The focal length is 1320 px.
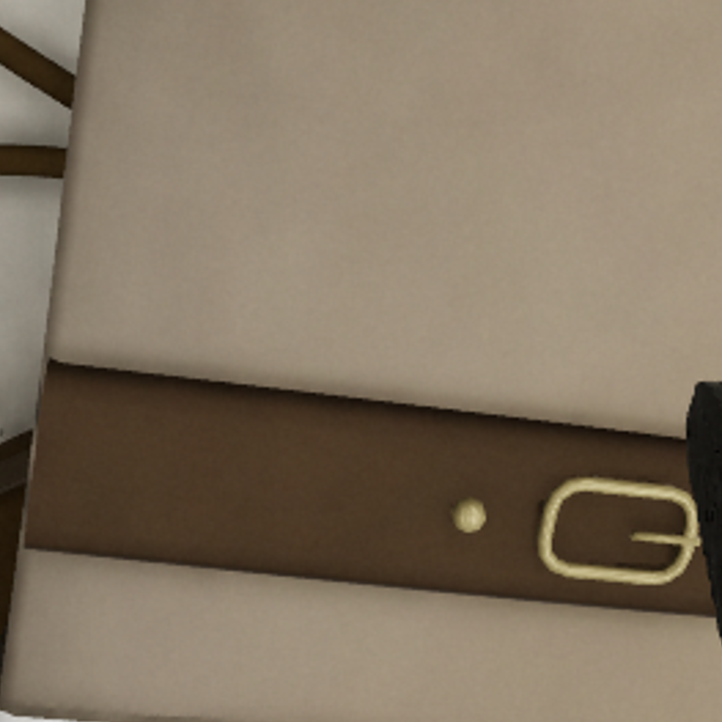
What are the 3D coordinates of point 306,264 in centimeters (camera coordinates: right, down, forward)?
(-0.9, -1.6, 21.0)

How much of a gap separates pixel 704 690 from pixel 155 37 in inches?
5.94

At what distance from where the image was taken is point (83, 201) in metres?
0.202

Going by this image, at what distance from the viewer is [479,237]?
21.2 cm

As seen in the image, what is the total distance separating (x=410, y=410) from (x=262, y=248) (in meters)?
0.037

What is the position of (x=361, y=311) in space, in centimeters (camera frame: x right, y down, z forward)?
(0.0, -0.8, 21.4)

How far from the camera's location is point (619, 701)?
0.802 feet

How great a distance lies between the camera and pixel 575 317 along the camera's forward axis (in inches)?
8.62

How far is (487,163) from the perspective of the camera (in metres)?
0.207

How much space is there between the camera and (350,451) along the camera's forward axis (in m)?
0.219

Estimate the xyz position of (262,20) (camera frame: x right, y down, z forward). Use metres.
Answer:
(-0.015, -0.051, 0.194)

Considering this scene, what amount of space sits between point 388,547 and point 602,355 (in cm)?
4.8

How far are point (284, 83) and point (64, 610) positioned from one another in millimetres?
96

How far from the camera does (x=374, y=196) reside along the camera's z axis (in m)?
0.207

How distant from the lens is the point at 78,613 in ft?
0.741

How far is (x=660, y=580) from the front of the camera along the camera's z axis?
232mm
